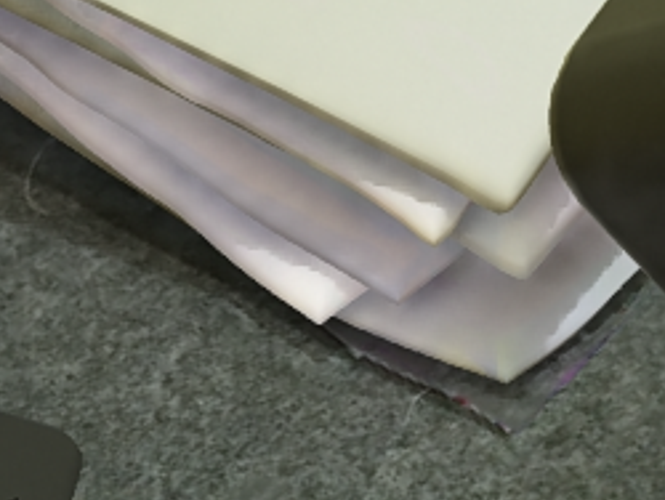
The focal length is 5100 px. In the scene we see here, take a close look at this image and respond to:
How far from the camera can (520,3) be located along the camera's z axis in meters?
1.650

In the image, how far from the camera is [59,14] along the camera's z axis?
169.1 centimetres

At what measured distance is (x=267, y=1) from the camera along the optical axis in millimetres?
1650

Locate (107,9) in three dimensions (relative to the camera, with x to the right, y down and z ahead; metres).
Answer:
(-0.073, -0.078, 1.654)

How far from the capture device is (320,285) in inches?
65.75

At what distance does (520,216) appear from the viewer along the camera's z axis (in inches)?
64.63

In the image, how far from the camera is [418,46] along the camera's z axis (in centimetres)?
164.0

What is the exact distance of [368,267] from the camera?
166.1 centimetres

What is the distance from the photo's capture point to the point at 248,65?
163.7 cm

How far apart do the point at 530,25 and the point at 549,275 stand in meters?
0.088

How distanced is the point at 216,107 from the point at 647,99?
2.206ft

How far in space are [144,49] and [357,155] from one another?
81mm

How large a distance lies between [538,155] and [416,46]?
0.183 ft

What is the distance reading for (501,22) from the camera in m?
1.646

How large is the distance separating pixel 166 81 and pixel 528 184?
0.129 metres

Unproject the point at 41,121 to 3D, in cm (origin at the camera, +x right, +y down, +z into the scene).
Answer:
(-9.9, -4.4, 174.6)

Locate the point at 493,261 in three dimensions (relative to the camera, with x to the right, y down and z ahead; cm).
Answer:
(5.2, 0.4, 164.4)

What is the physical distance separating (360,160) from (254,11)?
5.9cm
